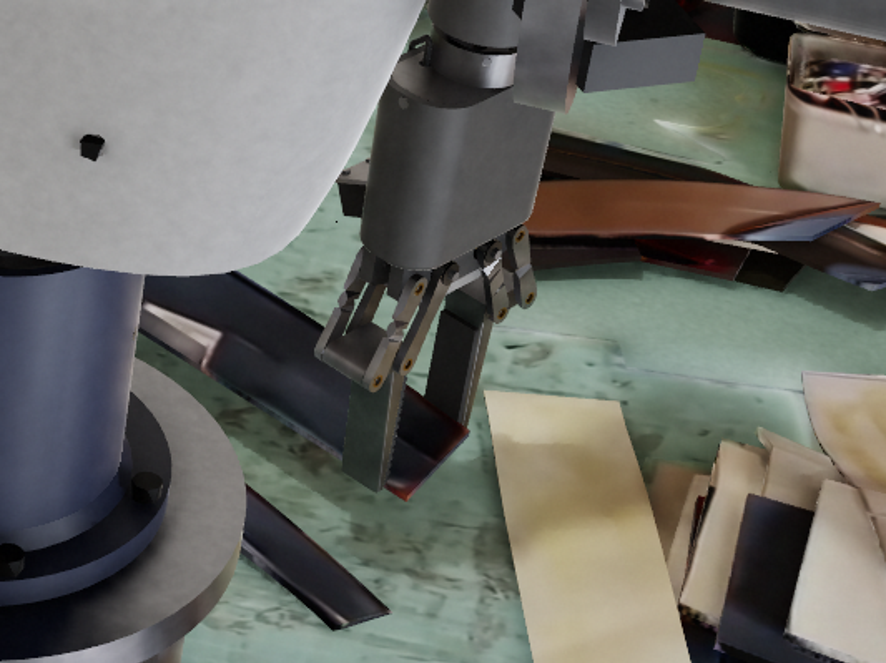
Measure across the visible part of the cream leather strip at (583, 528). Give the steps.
Actual span ≈ 6.5 cm
Endpoints: (510, 543), (652, 514)
Apparent span = √((652 - 510)² + (543 - 514)²) = 145 px
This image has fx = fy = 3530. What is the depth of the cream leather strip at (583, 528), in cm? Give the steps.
Depth = focal length · actual span / apparent span = 3530 · 6.5 / 145 = 158.2 cm
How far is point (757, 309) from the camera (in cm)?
175.4
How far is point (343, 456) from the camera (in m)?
1.534
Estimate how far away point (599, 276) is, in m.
1.754
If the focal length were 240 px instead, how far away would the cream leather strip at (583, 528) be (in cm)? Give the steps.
Depth = focal length · actual span / apparent span = 240 · 6.5 / 145 = 10.8 cm
